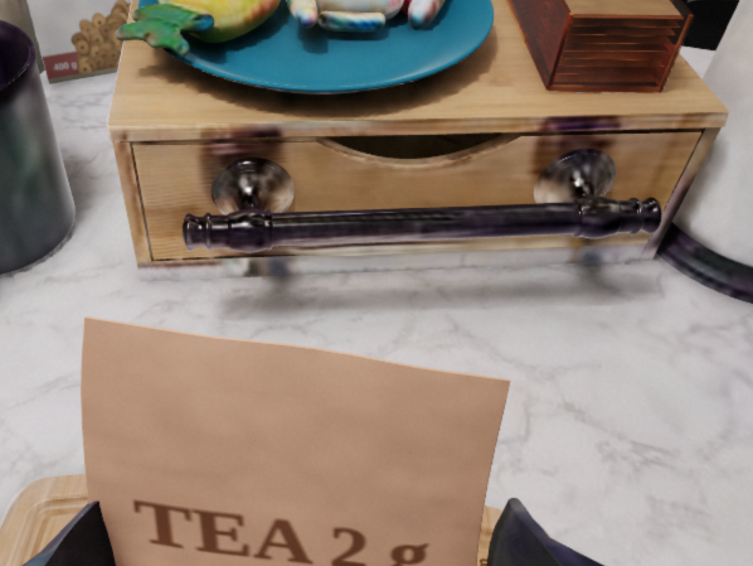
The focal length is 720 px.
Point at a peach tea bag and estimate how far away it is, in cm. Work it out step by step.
Position in the image: (355, 537)
Endpoints: (107, 528), (477, 554)
Size in pixels = sqrt((477 - 107)^2 + (554 - 528)^2) = 371 px
Physical size: about 6.1 cm
Depth = focal length * physical size / size in pixels = 720 * 6.1 / 371 = 11.8 cm
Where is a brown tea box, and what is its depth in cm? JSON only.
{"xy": [545, 34], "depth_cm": 48.3}
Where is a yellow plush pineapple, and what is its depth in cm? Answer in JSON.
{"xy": [217, 8], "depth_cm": 48.3}
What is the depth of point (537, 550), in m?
0.107
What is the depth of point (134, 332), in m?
0.107
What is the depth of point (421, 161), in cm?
48.8
